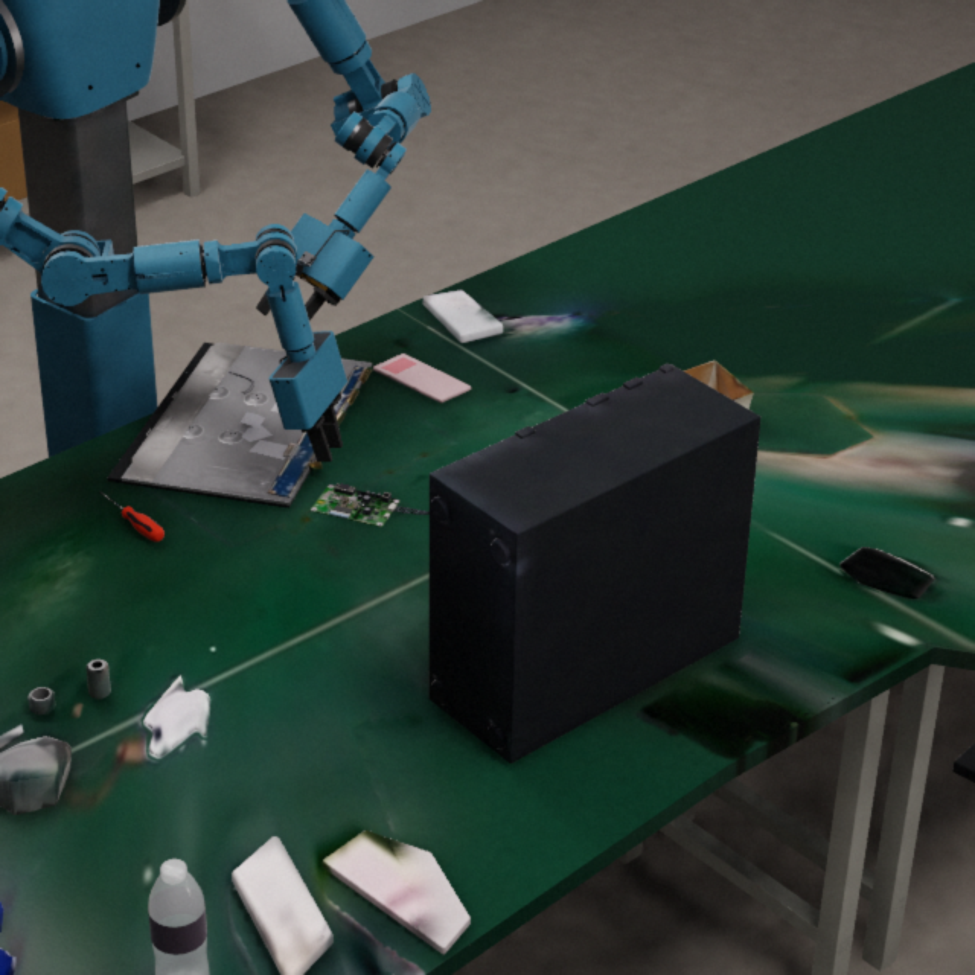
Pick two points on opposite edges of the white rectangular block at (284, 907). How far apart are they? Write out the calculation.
True size ≈ 7.6 cm
Edge pixels: (254, 924), (310, 893)
Apparent size = √((310 − 254)² + (924 − 893)²) = 64 px
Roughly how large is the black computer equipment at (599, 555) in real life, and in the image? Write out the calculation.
True size ≈ 46.7 cm
Edge pixels: (429, 637), (753, 481)
Apparent size = √((753 − 429)² + (637 − 481)²) = 360 px
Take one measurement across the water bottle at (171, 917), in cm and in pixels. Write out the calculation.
True size ≈ 6.0 cm
Edge pixels: (149, 918), (205, 916)
Apparent size = √((205 − 149)² + (918 − 916)²) = 56 px
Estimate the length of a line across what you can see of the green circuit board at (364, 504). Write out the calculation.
True size ≈ 11.6 cm
Edge pixels: (320, 495), (393, 511)
Apparent size = √((393 − 320)² + (511 − 495)²) = 75 px
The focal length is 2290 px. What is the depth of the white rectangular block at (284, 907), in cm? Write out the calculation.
Distance = focal length × true size / apparent size = 2290 × 7.6 / 64 = 271.9 cm
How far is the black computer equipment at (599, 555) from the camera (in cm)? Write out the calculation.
Distance = focal length × true size / apparent size = 2290 × 46.7 / 360 = 297.1 cm
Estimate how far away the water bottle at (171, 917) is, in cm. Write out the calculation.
Distance = focal length × true size / apparent size = 2290 × 6.0 / 56 = 245.4 cm
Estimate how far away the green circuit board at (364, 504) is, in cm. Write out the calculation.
Distance = focal length × true size / apparent size = 2290 × 11.6 / 75 = 354.2 cm
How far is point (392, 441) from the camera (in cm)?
353.1
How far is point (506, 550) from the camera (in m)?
2.74
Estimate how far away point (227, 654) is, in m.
3.09
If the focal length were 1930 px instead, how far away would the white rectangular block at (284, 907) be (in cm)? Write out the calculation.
Distance = focal length × true size / apparent size = 1930 × 7.6 / 64 = 229.2 cm
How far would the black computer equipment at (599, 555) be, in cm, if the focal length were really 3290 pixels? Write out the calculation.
Distance = focal length × true size / apparent size = 3290 × 46.7 / 360 = 426.8 cm
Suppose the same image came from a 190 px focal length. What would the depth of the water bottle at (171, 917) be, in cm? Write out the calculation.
Distance = focal length × true size / apparent size = 190 × 6.0 / 56 = 20.4 cm
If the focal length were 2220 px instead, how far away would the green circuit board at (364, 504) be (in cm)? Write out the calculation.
Distance = focal length × true size / apparent size = 2220 × 11.6 / 75 = 343.4 cm
